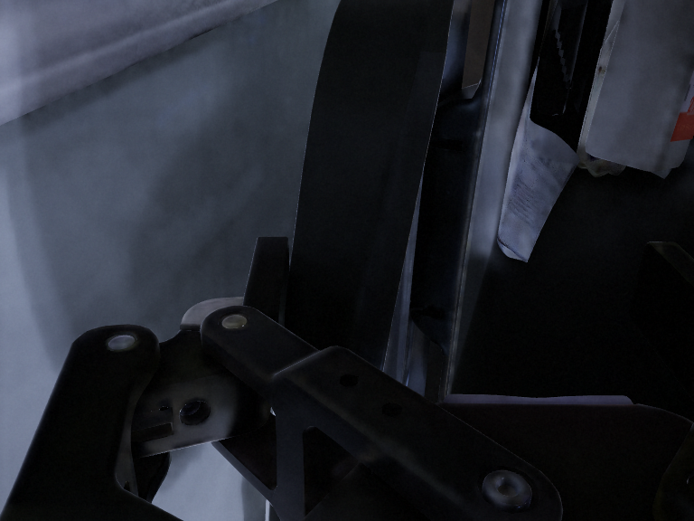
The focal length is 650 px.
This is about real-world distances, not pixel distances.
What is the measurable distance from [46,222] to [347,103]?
207mm

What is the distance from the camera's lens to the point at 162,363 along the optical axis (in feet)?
0.369

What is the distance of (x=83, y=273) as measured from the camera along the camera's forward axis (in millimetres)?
321

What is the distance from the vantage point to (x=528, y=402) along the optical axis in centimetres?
10.1

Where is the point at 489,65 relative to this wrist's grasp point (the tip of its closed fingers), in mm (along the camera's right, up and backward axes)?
(49, 103, -183)

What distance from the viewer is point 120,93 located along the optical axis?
0.326m

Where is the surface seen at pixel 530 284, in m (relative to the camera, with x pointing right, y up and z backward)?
(0.193, -0.025, -0.683)

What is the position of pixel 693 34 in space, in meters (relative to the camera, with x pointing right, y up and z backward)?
(0.328, 0.213, -0.615)

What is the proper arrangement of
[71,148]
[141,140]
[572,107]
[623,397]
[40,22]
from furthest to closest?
1. [572,107]
2. [141,140]
3. [71,148]
4. [40,22]
5. [623,397]

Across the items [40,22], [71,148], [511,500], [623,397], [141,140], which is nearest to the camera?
[511,500]

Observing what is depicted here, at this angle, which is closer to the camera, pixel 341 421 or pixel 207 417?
pixel 341 421

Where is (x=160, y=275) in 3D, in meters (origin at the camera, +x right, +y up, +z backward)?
(-0.114, -0.009, -0.397)

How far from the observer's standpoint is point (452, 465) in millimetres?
77

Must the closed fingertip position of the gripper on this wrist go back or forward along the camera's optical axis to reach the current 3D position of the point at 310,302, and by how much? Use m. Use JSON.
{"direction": "back", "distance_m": 0.036}

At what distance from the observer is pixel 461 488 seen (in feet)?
0.243

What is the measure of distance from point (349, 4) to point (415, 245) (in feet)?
0.965

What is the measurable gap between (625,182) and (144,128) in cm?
70.1

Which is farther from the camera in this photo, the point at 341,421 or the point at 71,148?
the point at 71,148

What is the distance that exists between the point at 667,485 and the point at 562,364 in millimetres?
547

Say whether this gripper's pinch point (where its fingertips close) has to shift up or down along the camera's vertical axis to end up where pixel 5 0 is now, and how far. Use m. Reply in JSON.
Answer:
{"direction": "up", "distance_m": 0.087}

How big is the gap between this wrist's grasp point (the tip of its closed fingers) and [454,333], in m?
0.298

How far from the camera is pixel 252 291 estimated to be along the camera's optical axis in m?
0.130

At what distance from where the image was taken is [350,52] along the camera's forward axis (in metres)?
0.132

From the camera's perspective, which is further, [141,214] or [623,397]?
[141,214]

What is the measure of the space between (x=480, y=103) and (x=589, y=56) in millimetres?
420

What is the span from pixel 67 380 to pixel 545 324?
0.590 metres

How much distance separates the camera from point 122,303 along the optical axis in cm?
36.0
